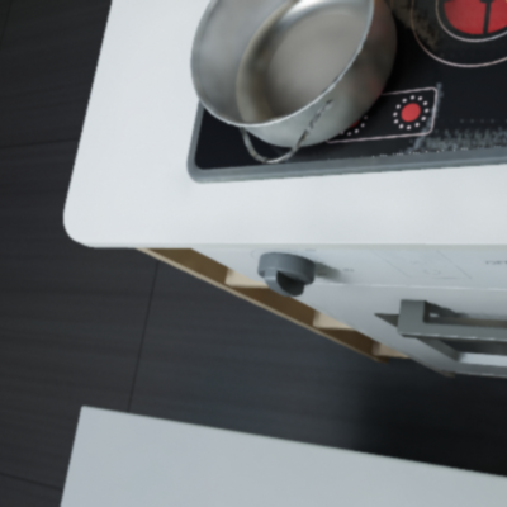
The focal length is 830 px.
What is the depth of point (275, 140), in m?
0.50
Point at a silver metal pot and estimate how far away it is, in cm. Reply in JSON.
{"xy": [295, 47], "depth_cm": 53.9}
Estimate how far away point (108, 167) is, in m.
0.62
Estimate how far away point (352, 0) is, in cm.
52.0
